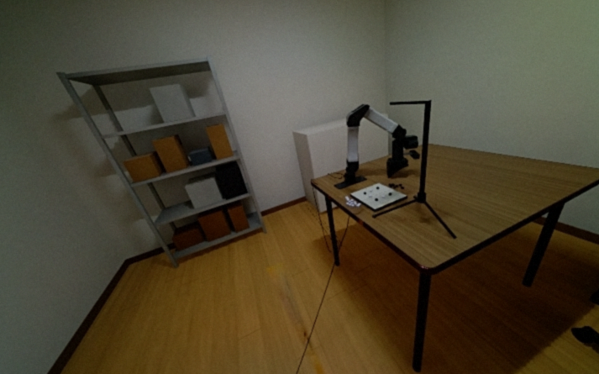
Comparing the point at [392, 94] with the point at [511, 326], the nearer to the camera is the point at [511, 326].
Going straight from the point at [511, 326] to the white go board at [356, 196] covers 105.4cm.
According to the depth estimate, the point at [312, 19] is 191.0cm from the camera.
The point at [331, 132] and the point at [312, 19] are 119.7cm apart.
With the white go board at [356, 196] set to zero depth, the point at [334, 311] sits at 27.4cm.
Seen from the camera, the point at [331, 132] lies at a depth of 190.9cm.
